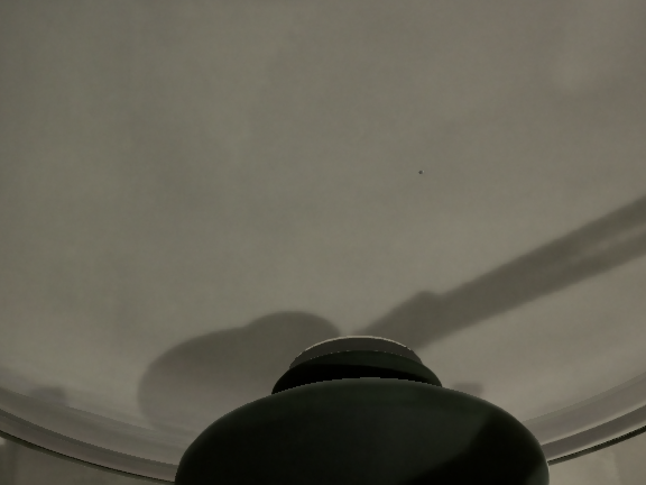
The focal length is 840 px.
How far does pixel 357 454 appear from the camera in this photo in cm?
10.1

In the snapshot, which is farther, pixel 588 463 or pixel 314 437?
pixel 588 463

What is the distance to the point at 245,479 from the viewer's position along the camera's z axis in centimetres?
10.6

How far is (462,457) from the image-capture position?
103 millimetres

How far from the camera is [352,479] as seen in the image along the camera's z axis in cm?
10.2

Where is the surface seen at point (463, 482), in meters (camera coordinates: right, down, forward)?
(0.018, 0.030, 0.104)

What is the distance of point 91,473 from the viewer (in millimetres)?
229

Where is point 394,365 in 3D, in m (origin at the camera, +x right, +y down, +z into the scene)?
(0.010, 0.018, 0.121)

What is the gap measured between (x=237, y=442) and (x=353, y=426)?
0.050ft

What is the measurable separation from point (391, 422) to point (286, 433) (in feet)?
0.042

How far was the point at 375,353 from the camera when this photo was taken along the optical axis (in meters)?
0.121

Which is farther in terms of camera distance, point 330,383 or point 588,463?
point 588,463

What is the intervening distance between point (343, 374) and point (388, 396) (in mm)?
20

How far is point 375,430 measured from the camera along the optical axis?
0.101m

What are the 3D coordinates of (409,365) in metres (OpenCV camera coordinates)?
(0.013, 0.018, 0.123)

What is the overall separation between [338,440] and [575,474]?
0.156m

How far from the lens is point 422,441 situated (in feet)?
0.333

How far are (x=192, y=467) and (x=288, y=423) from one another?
0.017 meters

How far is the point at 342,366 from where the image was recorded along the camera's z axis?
0.121m

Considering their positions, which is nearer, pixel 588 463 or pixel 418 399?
pixel 418 399

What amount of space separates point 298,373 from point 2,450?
0.403 feet
